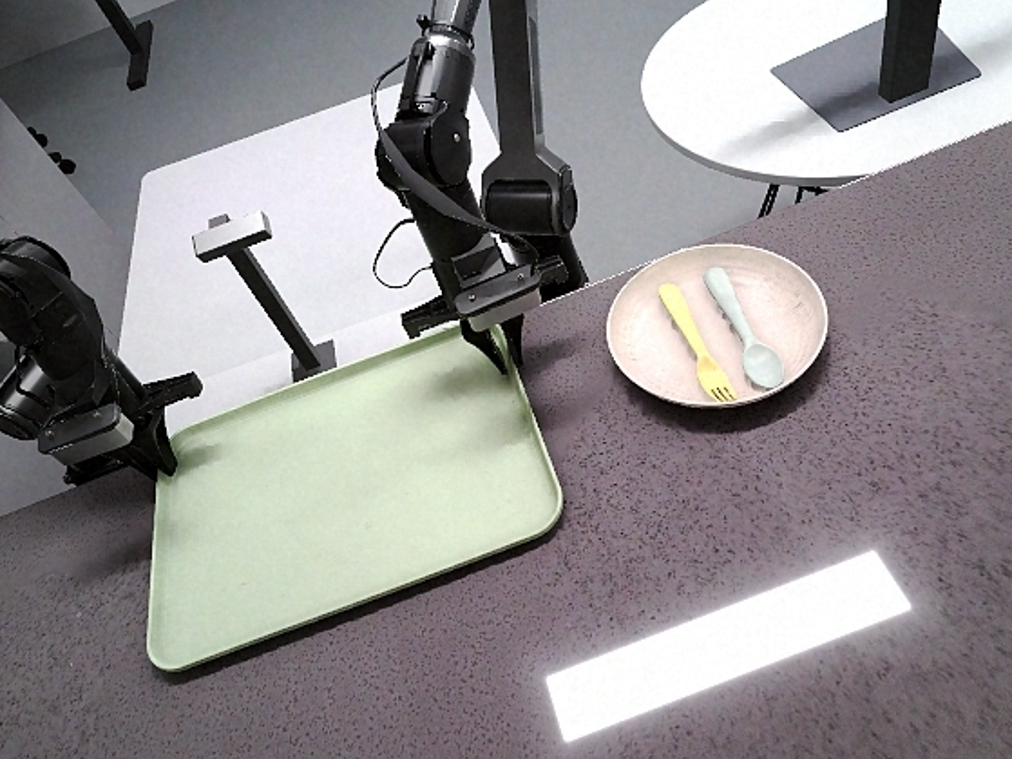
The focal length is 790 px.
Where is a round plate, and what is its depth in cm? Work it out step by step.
Location: (636, 321)
Endpoints: (606, 326), (827, 326)
Span in pixels = 827 - 606 = 221 px
Physical span: about 19.7 cm
Distance from the camera = focal length * physical span / span in pixels = 790 * 19.7 / 221 = 70.4 cm
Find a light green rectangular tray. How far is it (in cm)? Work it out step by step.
Location: (359, 462)
Endpoints: (152, 558), (533, 417)
Span in pixels = sqrt((533 - 152)^2 + (558 - 417)^2) = 406 px
Physical span: about 37.9 cm
Distance from the camera = focal length * physical span / span in pixels = 790 * 37.9 / 406 = 73.7 cm
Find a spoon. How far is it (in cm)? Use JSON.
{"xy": [764, 357], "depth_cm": 70.6}
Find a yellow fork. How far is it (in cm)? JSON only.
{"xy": [677, 312], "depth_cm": 75.9}
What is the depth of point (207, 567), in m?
0.720
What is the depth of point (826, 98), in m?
1.157
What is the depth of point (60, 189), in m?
2.228
